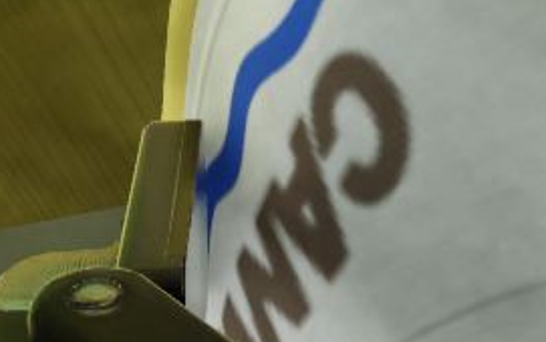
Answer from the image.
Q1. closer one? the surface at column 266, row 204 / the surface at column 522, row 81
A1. surface at column 522, row 81

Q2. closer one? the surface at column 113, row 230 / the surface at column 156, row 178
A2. surface at column 156, row 178

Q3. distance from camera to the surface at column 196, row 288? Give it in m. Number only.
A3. 0.138

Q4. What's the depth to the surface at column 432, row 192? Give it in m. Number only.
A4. 0.128

